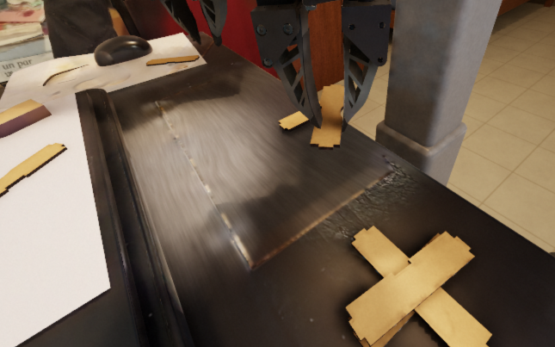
### Give me the depth of the point at (4, 276).
The camera is 7.4 inches from the point at (4, 276).

### distance the point at (173, 238) and the point at (4, 276)
It's about 3.4 inches.

### I'd like the distance from the camera to the point at (173, 238).
About 9.0 inches.

### Tell me how far into the scene the point at (254, 200) sits, measured from the camera.
It's roughly 9.3 inches from the lens.

### From where the camera is, is the point at (106, 230) the more distant one compared to the point at (373, 68)? (Y/N)
Y.

### The point at (103, 162) nearer to the lens than the point at (428, 299)? (Y/N)
N.

### Between the point at (373, 68) and the point at (106, 230), how far is it?
About 7.9 inches.

